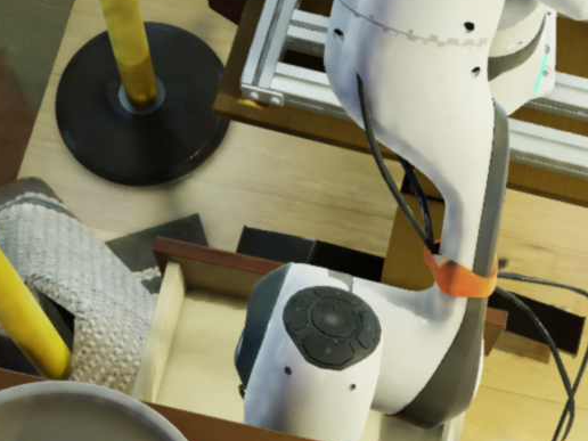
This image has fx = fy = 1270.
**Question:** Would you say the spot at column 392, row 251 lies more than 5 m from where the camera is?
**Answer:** No

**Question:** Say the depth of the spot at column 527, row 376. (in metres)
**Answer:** 2.31 m

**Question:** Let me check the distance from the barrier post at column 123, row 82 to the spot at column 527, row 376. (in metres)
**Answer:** 0.91 m

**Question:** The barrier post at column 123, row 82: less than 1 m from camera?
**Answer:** No

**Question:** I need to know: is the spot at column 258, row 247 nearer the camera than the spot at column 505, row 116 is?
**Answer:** No

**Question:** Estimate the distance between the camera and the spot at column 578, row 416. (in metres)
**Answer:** 2.29 m

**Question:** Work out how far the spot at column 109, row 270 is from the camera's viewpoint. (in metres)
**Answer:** 2.21 m

